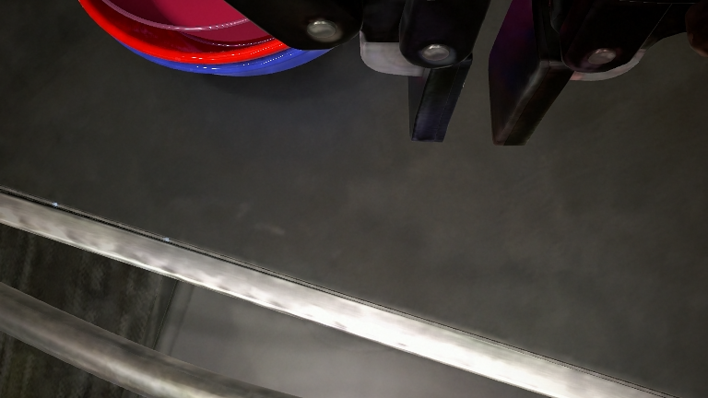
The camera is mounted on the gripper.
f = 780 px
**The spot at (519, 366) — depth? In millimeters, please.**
324 millimeters

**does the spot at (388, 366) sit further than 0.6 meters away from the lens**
yep

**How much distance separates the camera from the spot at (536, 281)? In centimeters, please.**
28.8 centimeters

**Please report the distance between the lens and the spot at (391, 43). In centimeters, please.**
13.2 centimeters

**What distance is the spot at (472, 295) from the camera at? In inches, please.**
11.5 inches

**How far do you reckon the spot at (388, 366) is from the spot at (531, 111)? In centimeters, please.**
101.4 centimeters

